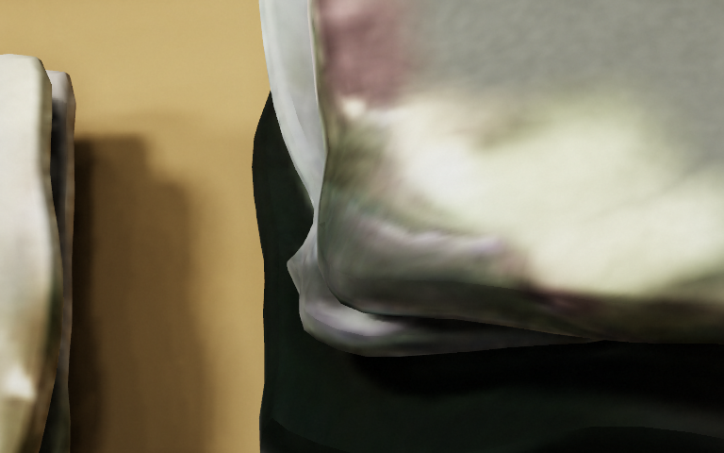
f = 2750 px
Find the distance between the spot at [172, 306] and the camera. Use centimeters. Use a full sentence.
The z-distance from the camera to the spot at [172, 306] is 64.3 cm.
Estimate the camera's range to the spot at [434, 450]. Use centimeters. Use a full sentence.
As far as I can tell, the spot at [434, 450] is 53.7 cm from the camera.
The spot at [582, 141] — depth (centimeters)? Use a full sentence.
The camera depth at the spot at [582, 141] is 54.8 cm.
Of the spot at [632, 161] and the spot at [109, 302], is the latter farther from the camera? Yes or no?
Yes
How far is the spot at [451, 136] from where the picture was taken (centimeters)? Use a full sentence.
The spot at [451, 136] has a depth from the camera of 55.1 cm.
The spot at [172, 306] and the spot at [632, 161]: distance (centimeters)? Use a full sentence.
The distance separating the spot at [172, 306] and the spot at [632, 161] is roughly 14.4 cm.
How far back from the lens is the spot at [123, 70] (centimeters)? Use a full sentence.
The spot at [123, 70] sits 68.5 cm from the camera.
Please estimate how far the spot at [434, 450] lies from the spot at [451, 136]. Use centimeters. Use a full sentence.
Taking depth into account, the spot at [434, 450] and the spot at [451, 136] are 6.3 cm apart.
